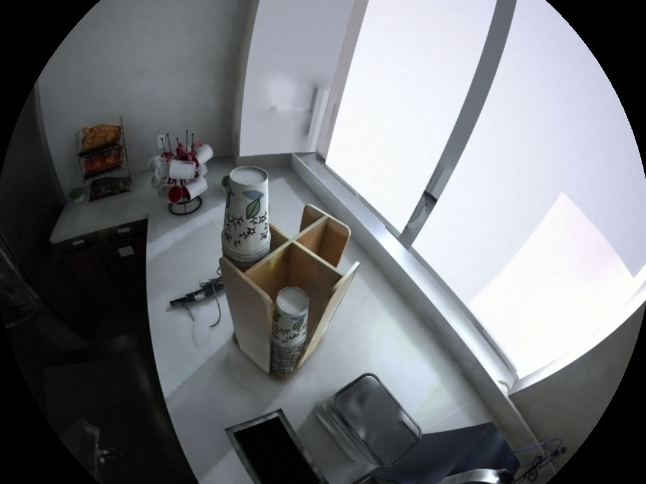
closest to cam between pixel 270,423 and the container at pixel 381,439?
the container at pixel 381,439

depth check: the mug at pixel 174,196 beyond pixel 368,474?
yes

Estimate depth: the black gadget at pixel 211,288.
around 74.0 cm

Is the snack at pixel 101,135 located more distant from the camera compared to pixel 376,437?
yes

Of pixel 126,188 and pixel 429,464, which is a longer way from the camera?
pixel 126,188

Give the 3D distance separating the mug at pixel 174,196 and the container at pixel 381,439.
around 126.2 cm

